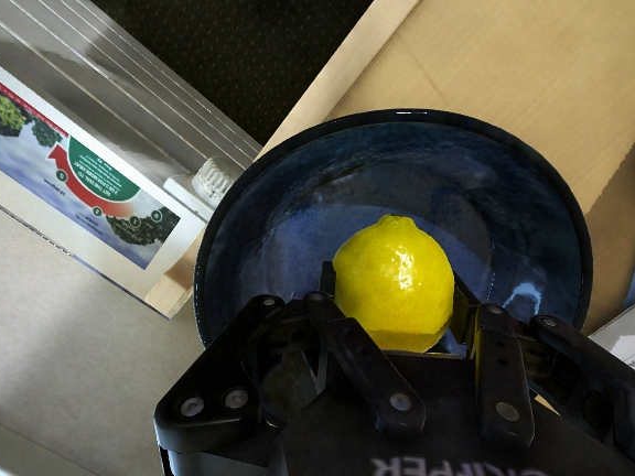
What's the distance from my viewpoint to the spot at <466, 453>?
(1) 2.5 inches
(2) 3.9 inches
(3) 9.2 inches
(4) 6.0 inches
1
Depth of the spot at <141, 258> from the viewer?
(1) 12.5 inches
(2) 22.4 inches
1
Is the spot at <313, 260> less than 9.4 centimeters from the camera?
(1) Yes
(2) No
2
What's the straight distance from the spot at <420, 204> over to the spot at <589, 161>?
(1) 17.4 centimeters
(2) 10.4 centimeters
2
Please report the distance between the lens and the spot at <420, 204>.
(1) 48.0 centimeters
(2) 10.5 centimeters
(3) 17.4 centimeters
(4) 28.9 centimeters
3
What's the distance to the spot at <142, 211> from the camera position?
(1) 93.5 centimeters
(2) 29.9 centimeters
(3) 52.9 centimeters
2
